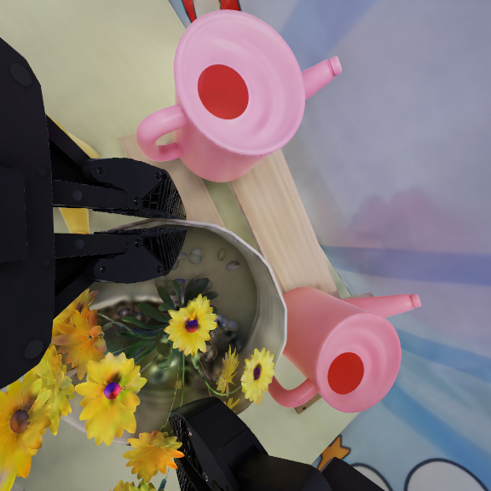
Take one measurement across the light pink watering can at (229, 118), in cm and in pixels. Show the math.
True size ≈ 13.9 cm
Edge pixels: (201, 177), (273, 29)
Size in pixels = √((273 - 201)² + (177 - 29)²) = 165 px
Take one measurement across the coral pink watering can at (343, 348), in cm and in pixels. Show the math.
True size ≈ 11.7 cm
Edge pixels: (339, 410), (348, 298)
Size in pixels = √((348 - 339)² + (410 - 298)²) = 112 px
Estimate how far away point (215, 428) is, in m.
0.156
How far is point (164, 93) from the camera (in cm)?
39.1
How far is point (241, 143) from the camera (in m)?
0.184
